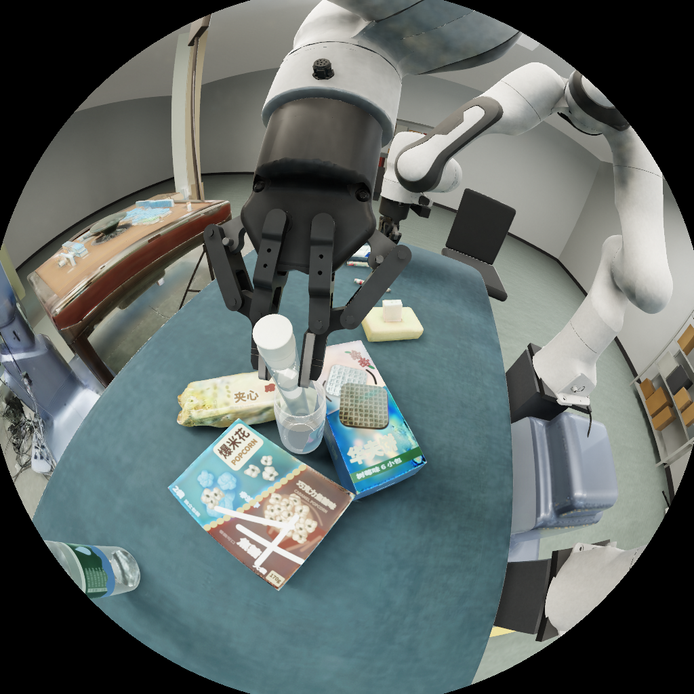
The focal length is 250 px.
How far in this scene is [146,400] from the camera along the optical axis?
0.304 meters

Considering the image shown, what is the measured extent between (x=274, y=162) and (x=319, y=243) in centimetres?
5.2

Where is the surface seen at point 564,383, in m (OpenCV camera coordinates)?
(0.483, 0.080, 0.397)

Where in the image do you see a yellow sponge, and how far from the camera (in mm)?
[375,329], 442 mm

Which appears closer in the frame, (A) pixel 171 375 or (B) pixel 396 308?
(A) pixel 171 375

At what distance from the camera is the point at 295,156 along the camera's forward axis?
94 mm

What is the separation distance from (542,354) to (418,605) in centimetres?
56.1

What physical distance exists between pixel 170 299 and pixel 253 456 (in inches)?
73.57

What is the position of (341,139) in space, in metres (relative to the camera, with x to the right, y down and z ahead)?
(-0.003, -0.103, 0.093)

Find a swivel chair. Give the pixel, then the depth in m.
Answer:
(492, 226), 1.365 m

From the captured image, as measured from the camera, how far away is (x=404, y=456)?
0.890ft

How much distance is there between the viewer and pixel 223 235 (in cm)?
13.3

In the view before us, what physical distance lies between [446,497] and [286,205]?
37.4 centimetres

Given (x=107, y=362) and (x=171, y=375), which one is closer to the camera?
(x=171, y=375)

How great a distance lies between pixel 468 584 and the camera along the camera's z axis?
0.190 m

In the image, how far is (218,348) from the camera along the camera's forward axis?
0.401 m

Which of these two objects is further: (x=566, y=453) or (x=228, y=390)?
(x=566, y=453)

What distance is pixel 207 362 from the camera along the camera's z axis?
37.7 cm

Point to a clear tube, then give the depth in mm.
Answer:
(282,369), 133 mm

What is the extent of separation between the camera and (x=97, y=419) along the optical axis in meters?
0.254
